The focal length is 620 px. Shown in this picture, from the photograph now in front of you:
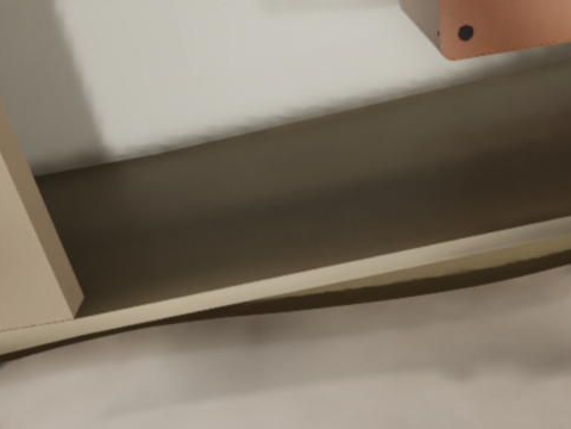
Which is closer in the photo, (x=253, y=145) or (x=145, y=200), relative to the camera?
(x=145, y=200)

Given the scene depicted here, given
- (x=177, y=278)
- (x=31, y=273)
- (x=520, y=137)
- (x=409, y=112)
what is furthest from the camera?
(x=409, y=112)

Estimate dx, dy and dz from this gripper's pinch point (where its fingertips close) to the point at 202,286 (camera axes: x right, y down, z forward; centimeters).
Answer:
(-6.4, 5.8, 42.1)

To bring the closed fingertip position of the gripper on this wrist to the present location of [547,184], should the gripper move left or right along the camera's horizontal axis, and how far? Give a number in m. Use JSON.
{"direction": "right", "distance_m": 0.218}

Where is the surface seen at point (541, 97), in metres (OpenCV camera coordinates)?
(0.279, -0.128, 0.670)

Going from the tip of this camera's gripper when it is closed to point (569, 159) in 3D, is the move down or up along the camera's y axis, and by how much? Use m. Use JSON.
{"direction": "up", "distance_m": 0.047}

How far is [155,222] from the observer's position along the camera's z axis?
0.631 meters

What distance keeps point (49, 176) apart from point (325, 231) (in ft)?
1.468

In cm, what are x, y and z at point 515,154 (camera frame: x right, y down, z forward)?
(21.3, -5.6, 56.9)

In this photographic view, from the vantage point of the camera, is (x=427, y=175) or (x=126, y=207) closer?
(x=427, y=175)

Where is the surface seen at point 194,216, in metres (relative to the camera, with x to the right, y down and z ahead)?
(-0.090, 0.002, 0.621)

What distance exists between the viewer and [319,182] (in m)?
0.618

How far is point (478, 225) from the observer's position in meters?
0.473

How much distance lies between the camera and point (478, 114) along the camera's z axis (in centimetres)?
66.9

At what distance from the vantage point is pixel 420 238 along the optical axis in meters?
0.477

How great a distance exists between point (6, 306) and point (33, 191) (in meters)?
0.097

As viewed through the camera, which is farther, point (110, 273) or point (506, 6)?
point (110, 273)

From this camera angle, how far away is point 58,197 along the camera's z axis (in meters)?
0.746

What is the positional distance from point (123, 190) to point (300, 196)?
0.238 m

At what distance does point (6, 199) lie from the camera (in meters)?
0.450

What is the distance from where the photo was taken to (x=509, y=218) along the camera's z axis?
0.471 metres

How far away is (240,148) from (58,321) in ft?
1.081

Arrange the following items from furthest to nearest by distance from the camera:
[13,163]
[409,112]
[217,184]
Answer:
[409,112]
[217,184]
[13,163]

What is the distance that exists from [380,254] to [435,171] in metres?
0.145

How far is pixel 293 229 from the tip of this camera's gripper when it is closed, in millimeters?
475

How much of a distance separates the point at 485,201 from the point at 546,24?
147mm

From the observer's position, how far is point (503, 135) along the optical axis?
0.610 meters
